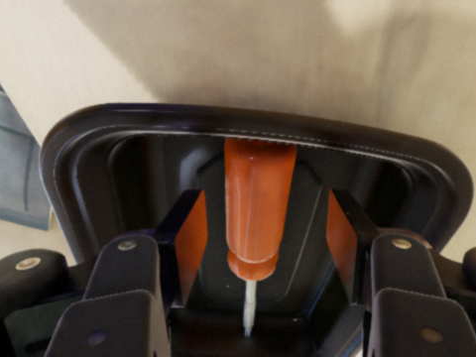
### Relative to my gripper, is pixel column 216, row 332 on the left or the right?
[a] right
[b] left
b

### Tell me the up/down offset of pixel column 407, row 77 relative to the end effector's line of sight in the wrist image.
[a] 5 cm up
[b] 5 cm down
a

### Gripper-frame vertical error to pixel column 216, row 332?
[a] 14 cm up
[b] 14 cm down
b

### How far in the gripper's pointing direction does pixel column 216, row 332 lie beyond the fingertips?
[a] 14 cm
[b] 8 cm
b

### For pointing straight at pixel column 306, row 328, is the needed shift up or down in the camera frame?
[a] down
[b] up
a

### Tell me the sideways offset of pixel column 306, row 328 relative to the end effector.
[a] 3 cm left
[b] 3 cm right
b

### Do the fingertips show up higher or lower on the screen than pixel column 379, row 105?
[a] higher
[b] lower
b

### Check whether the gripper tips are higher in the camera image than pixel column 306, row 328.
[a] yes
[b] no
a

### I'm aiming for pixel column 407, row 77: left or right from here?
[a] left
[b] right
b

